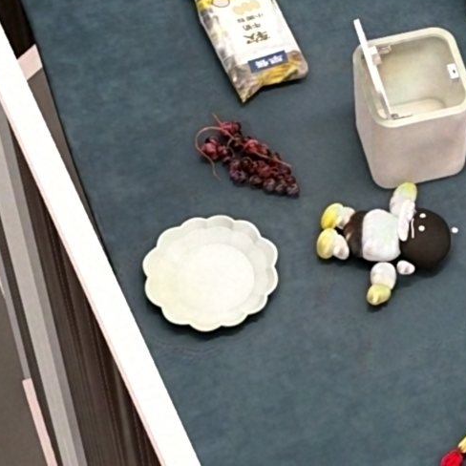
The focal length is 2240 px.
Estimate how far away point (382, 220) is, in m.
2.927
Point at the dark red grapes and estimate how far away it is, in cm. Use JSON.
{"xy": [210, 148], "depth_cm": 299.6}
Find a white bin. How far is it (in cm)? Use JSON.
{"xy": [390, 76], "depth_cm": 302.2}
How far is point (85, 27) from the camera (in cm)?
313.4
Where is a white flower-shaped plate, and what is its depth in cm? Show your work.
Location: (180, 270)
Edges: (147, 280), (273, 266)
Span in pixels = √((273 − 147)² + (280 − 266)²) = 127 px
True span ≈ 16.3 cm
Depth = focal length × true span / span in pixels = 2240 × 16.3 / 127 = 287.5 cm
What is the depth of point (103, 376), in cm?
200.4
